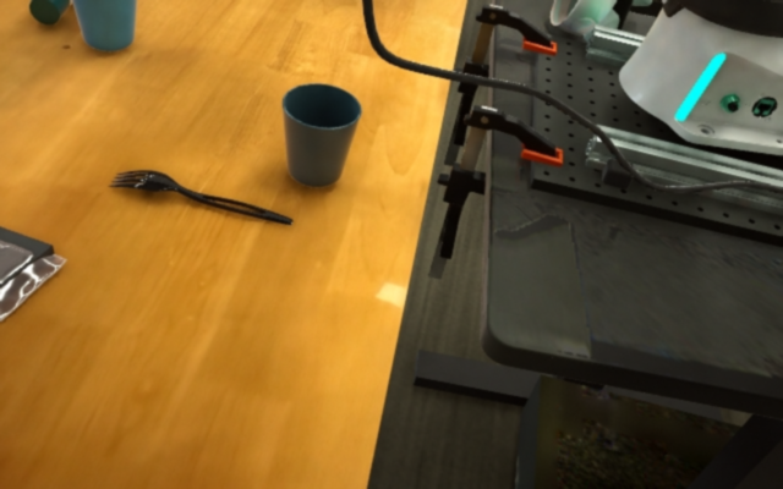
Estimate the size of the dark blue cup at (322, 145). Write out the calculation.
Actual span ≈ 10.2 cm
Opposite edges: (322, 84), (322, 187)
Span in pixels = 187 - 84 = 103 px
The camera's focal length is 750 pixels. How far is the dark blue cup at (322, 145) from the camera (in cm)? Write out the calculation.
Depth = focal length × actual span / span in pixels = 750 × 10.2 / 103 = 74.3 cm
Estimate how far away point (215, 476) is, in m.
0.522
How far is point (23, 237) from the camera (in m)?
0.629
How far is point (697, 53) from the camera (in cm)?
71.6
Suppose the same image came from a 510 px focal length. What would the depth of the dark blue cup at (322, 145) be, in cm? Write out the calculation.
Depth = focal length × actual span / span in pixels = 510 × 10.2 / 103 = 50.5 cm
